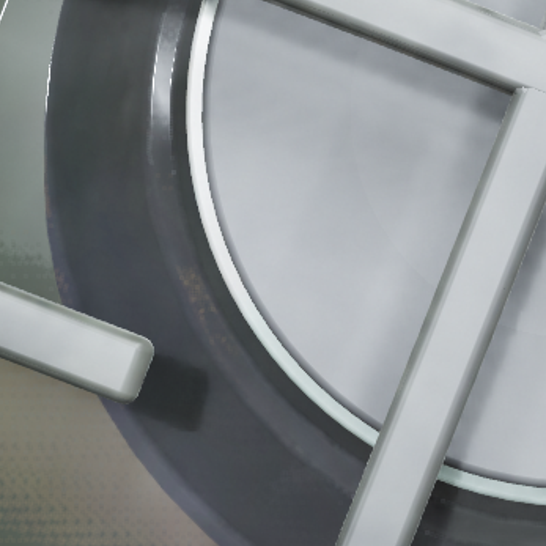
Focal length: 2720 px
lens-to-spot at pixel column 239, row 51 distance (m)	0.406
lens-to-spot at pixel column 263, row 25 distance (m)	0.406
lens-to-spot at pixel column 41, row 499 distance (m)	0.445
lens-to-spot at pixel column 529, row 372 distance (m)	0.401
lens-to-spot at pixel column 414, row 3 distance (m)	0.369
lens-to-spot at pixel column 337, row 378 distance (m)	0.404
viewer distance to the spot at pixel column 95, row 21 (m)	0.439
